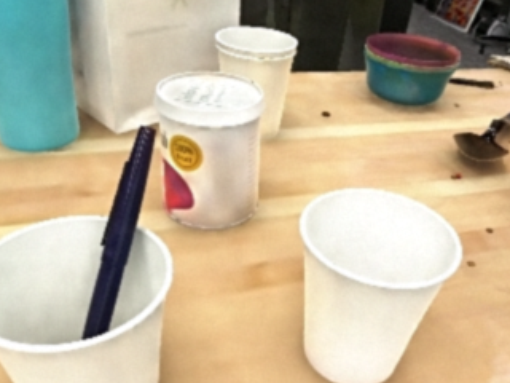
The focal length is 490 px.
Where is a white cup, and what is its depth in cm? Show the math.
Position in the image: (381, 257)
Endpoints: (378, 190), (386, 378)
Size in pixels = √((386 - 378)² + (378 - 190)²) = 188 px
True size ≈ 10.3 cm
Distance from the camera = focal length · true size / size in pixels = 490 · 10.3 / 188 = 26.8 cm
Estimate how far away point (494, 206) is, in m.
0.444
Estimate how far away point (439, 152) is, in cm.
52.4
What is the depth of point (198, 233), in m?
0.369
